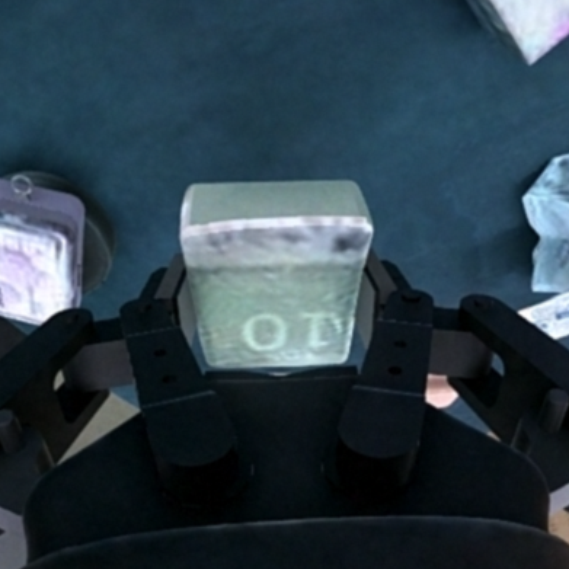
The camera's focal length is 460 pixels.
- The gripper must shift which way to line up with the pale purple small box @ (15,249), left or right?
- left
- How far ahead of your fingertips is the pale purple small box @ (15,249), counting only the way the gripper faces in centimeters?
- 5.2 cm
